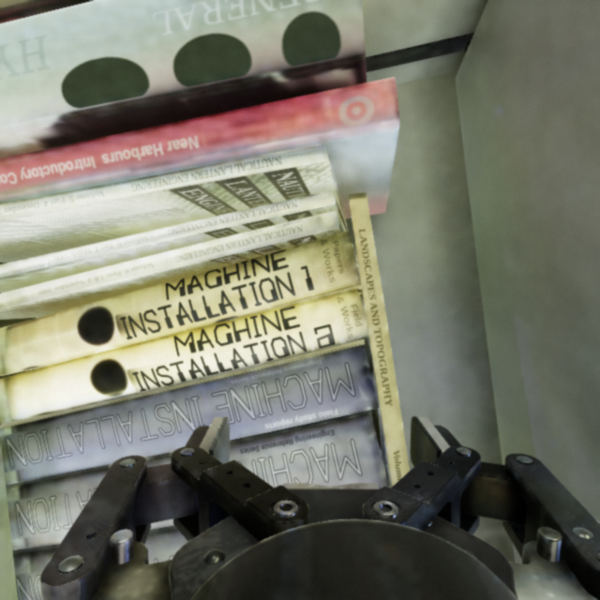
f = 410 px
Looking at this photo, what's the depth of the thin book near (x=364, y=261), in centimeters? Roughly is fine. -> It's about 18 centimeters away.
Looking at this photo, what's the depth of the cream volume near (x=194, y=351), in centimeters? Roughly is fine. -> It's about 23 centimeters away.
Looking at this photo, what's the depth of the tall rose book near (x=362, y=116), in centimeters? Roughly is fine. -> It's about 16 centimeters away.
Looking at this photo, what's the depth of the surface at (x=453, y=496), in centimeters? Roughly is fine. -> It's about 13 centimeters away.
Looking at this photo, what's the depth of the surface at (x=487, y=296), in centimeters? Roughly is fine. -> It's about 35 centimeters away.
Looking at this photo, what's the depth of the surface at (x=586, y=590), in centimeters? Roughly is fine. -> It's about 10 centimeters away.
